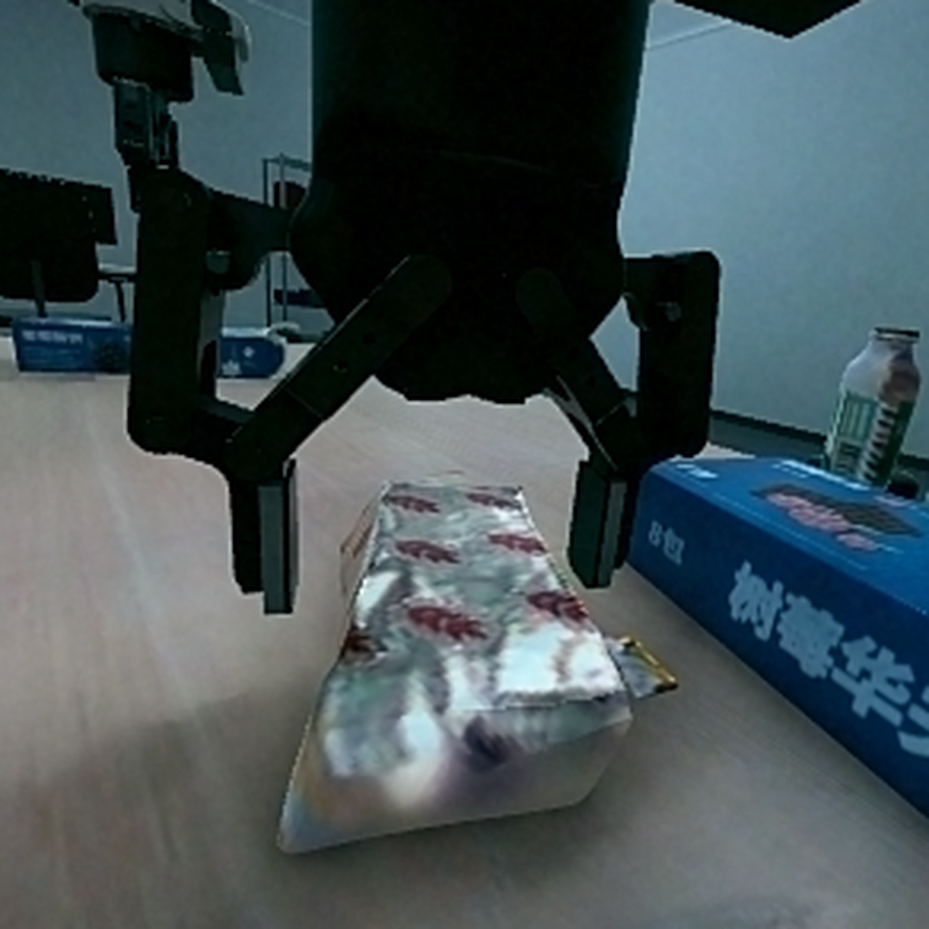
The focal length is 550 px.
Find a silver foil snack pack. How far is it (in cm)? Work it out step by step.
Position in the image: (488, 701)
Edges: (337, 655), (632, 720)
Span in pixels = √((632 − 337)² + (720 − 655)²) = 302 px
Actual span ≈ 7.0 cm
Distance from the camera = focal length × actual span / span in pixels = 550 × 7.0 / 302 = 12.7 cm
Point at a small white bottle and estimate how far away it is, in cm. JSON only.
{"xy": [860, 421], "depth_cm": 32.9}
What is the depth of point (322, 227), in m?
0.121
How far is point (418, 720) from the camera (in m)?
0.118
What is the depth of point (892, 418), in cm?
32.2
